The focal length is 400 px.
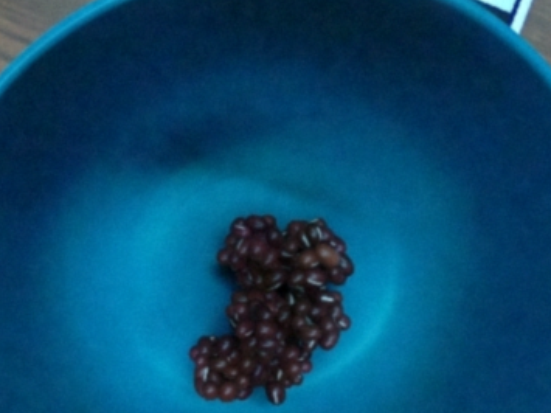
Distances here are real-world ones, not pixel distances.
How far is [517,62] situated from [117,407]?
0.514 ft

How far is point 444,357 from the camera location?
0.14 meters

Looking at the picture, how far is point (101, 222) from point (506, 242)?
132 millimetres

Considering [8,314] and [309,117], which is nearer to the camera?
[8,314]

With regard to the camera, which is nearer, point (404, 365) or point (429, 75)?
point (429, 75)

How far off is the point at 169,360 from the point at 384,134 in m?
0.12

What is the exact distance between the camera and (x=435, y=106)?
0.12 meters

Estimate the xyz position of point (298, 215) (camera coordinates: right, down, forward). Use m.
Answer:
(0.008, 0.005, 0.152)

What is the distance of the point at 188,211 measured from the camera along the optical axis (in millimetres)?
146

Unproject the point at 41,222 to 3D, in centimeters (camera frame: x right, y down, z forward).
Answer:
(-7.2, 0.5, 11.4)

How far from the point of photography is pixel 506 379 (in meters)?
0.12

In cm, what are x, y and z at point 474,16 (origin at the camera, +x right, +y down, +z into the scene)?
(3.6, -3.4, 8.5)

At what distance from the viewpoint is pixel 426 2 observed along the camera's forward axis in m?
0.09

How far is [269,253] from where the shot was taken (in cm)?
13.3

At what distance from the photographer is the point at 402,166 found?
0.14 meters

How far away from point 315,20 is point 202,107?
0.05 meters

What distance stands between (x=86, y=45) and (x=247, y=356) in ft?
0.35

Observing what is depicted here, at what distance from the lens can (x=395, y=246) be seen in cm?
15.8

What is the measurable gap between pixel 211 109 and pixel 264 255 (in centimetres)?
5.2

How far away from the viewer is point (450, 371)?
0.14 meters
